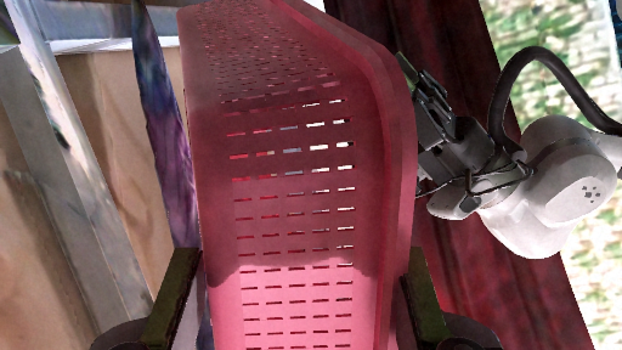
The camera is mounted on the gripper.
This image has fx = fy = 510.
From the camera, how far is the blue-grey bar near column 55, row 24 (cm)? I'd say 57.9 cm.
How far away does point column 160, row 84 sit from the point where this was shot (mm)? It's 677 mm away.
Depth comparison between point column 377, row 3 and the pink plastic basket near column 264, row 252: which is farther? That's point column 377, row 3.
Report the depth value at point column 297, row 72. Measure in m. Roughly 0.145 m from the viewpoint.
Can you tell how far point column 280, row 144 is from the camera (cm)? Close to 12.7 cm.
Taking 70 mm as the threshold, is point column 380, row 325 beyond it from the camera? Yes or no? Yes.
